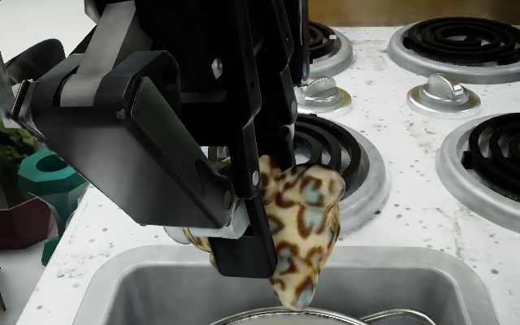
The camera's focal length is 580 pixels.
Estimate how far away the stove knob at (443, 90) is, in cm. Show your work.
Actual size ≈ 3.4 cm
Opposite edges: (424, 84), (467, 98)
Size in the image = √((467 − 424)² + (98 − 84)²) = 45 px
Depth = focal length × actual size ÷ size in the image = 580 × 3.4 ÷ 45 = 43.8 cm
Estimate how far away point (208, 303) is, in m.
0.298
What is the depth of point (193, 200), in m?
0.143
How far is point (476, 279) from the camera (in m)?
0.274
